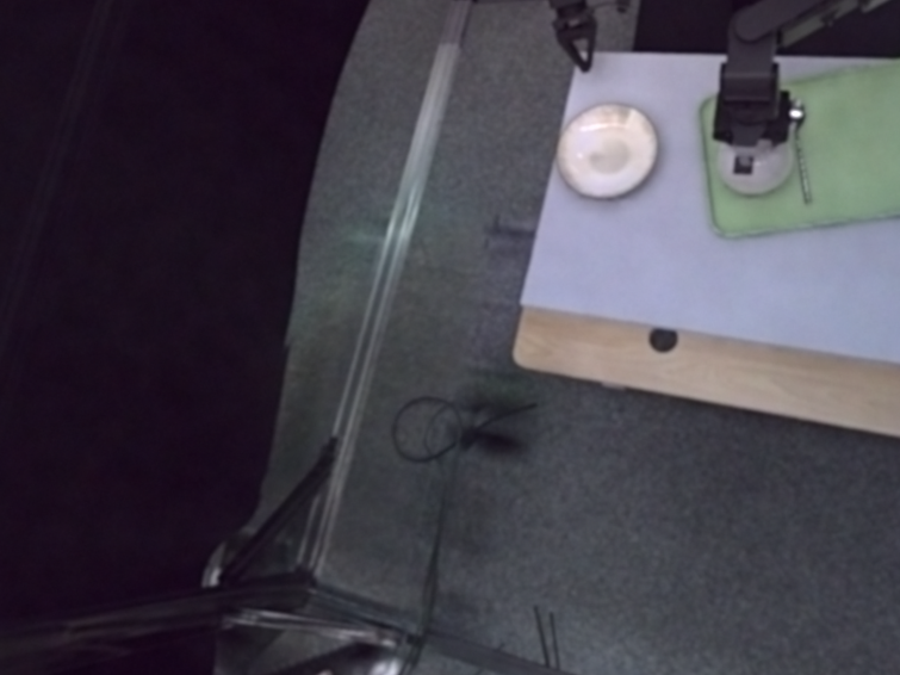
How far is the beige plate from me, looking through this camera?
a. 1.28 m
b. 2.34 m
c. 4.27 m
a. 1.28 m
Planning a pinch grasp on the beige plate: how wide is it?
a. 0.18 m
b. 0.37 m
a. 0.18 m
